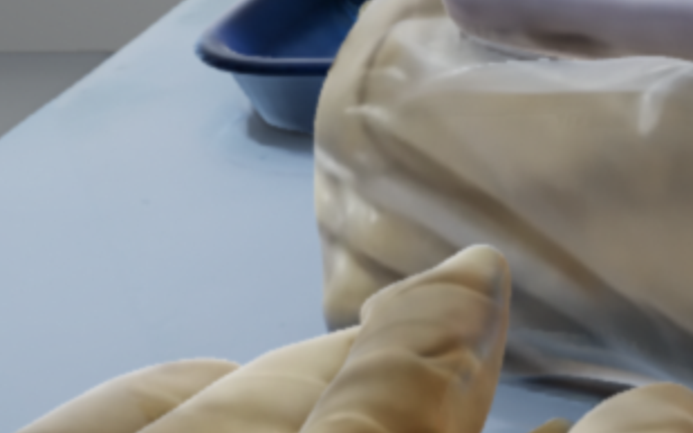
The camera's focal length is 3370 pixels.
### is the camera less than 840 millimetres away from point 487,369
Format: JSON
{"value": true}

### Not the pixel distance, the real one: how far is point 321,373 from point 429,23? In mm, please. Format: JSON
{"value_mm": 141}

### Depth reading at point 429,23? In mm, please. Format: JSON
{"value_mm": 766}

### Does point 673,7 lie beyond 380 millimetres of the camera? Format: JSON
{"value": true}

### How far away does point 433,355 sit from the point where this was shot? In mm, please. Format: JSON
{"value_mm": 605}

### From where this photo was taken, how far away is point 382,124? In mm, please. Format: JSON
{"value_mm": 743}

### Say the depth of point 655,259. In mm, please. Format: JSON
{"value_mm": 676}

